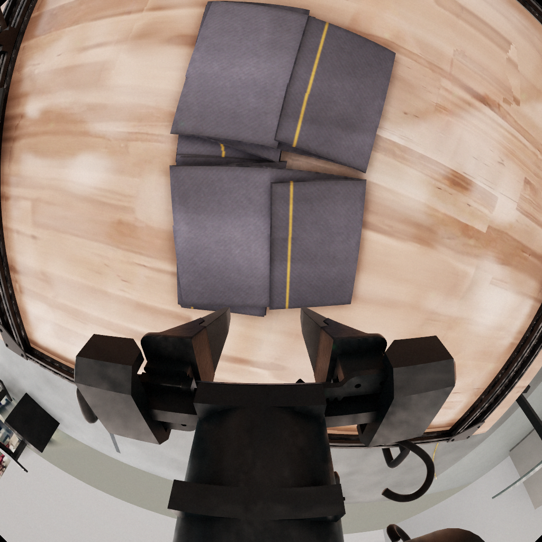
Input: Which is at less depth: the denim trousers at (239,55) or the point at (198,297)?
Output: the denim trousers at (239,55)
Input: Which is at less depth: the point at (432,318) or the point at (437,64)?
Output: the point at (437,64)
Input: Which is at less depth: the point at (155,232) or the point at (386,109)?
Output: the point at (386,109)
Input: What's the depth to the point at (396,11)?
Output: 13.8 centimeters
Input: What's the distance from my viewpoint to the point at (402,184)?
Output: 21.2 centimeters
Input: So how far is the point at (432,318) from the point at (437,64)?
Output: 28.2 centimeters
